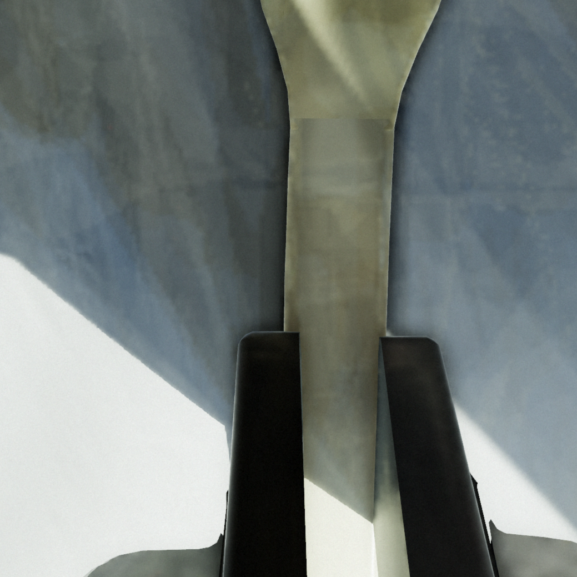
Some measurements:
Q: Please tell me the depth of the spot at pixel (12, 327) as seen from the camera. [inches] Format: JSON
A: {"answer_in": 4}
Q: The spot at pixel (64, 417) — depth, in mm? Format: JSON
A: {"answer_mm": 112}
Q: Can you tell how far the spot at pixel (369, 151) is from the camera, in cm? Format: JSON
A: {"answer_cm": 9}
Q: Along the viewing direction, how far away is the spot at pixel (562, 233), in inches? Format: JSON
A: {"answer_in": 4}
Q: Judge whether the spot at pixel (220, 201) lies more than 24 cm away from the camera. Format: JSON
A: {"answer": false}
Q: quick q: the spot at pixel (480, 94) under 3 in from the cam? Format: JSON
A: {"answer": false}
